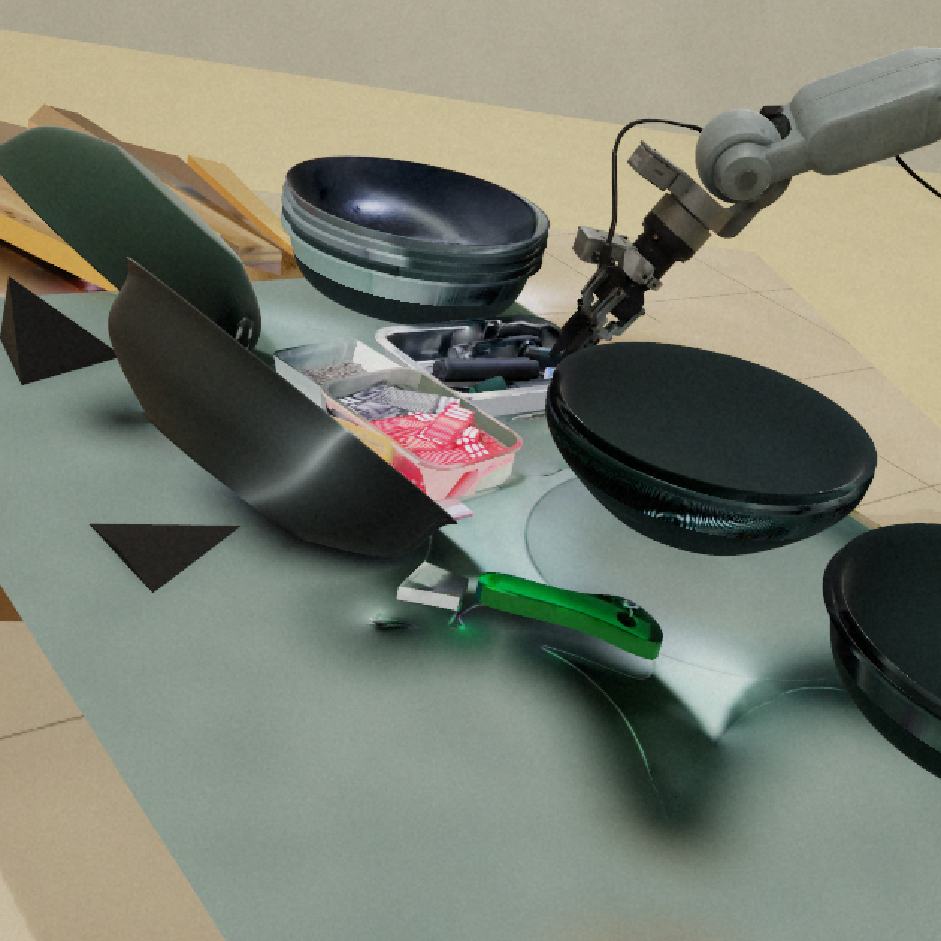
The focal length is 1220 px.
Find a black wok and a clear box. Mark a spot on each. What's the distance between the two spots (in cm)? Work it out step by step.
Black wok: at (289, 456), depth ≈ 87.2 cm
Clear box: at (435, 484), depth ≈ 113.4 cm
Gap across the image ≈ 8.2 cm
Depth gap = 113.4 - 87.2 = 26.2 cm
Distance = sqrt(gap across the image^2 + depth gap^2) = sqrt(8.2^2 + 26.2^2) = 27.5 cm
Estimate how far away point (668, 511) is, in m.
1.069
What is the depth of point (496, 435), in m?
1.220
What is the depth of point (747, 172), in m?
1.284
